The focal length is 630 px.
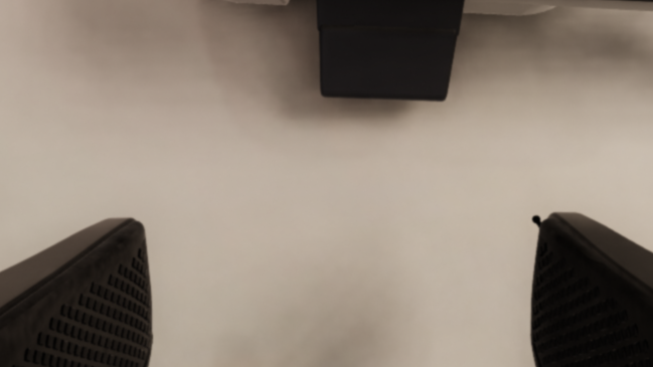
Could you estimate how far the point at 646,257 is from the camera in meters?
0.071

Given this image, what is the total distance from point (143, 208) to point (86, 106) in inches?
1.02

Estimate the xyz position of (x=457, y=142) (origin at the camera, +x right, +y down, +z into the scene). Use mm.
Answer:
(29, -9, 137)

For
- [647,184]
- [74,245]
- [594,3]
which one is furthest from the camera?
[647,184]

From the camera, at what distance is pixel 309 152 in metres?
0.139

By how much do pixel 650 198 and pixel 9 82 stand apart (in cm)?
14.3

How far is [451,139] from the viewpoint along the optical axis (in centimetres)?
13.7

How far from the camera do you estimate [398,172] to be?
0.452ft

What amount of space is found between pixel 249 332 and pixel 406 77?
0.066 meters

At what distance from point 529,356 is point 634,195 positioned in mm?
42

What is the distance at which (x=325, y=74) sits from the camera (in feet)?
0.392

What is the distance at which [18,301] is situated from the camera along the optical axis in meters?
0.066

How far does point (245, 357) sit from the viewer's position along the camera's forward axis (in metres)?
0.142

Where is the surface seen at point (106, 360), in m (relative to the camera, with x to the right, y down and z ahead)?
(-0.028, 0.022, 0.083)

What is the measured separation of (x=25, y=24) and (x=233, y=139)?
0.053m

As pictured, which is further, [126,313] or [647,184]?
[647,184]

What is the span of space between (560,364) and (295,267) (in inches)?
2.68

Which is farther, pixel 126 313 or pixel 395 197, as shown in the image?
pixel 395 197

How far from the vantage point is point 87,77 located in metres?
0.142

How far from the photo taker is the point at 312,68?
138 millimetres

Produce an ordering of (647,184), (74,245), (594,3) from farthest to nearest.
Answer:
(647,184) → (594,3) → (74,245)

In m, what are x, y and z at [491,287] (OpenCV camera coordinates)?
(0.036, 0.022, 0.137)

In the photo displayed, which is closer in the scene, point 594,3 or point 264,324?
point 594,3
